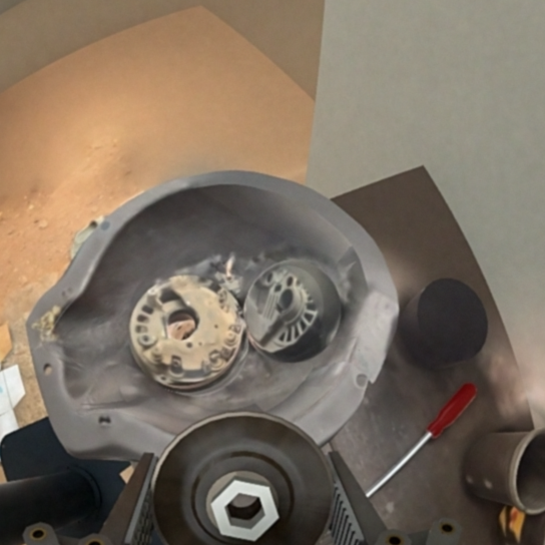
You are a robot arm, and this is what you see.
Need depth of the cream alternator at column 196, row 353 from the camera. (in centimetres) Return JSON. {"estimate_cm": 30.7}
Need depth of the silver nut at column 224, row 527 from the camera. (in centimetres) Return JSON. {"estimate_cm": 9.8}
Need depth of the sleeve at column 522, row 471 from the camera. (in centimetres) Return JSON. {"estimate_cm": 36.6}
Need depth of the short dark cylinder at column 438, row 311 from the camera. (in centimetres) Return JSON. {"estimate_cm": 42.7}
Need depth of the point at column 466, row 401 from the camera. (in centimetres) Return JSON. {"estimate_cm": 41.0}
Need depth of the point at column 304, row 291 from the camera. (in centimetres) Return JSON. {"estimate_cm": 35.1}
